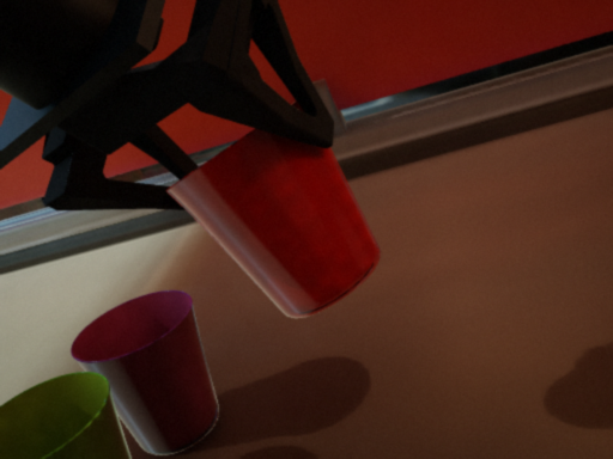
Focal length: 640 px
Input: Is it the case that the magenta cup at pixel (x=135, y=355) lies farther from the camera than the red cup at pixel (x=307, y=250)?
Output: Yes
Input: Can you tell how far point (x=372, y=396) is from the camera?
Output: 39.0 centimeters
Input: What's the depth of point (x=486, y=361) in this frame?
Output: 38.7 centimeters
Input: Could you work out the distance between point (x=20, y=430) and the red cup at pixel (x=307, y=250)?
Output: 20.2 centimeters
